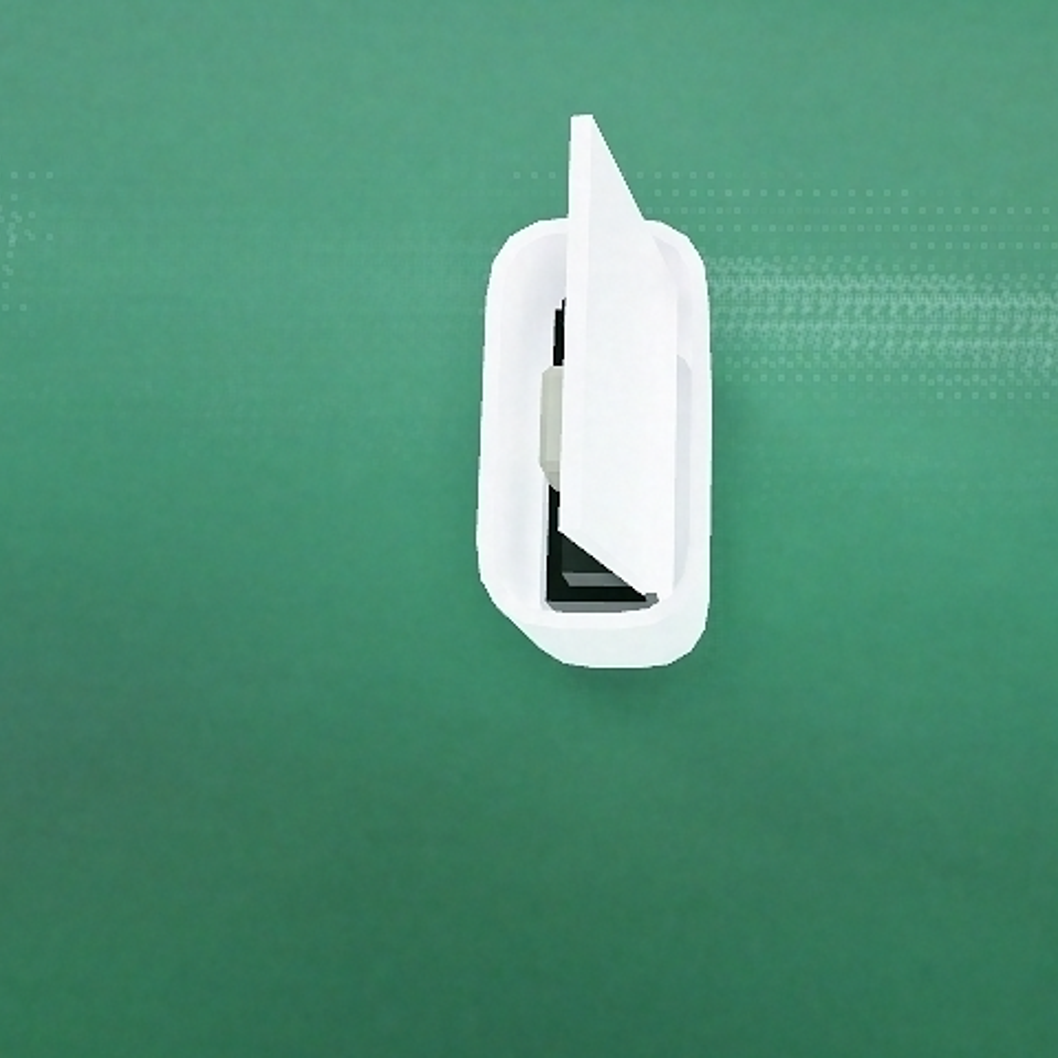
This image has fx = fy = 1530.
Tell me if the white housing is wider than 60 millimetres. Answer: no
